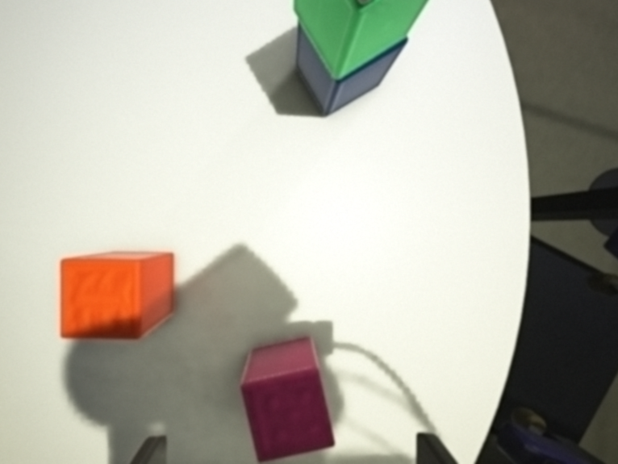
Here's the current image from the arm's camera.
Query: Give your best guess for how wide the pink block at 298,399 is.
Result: around 5.2 cm
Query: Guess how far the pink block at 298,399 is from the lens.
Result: around 16.2 cm
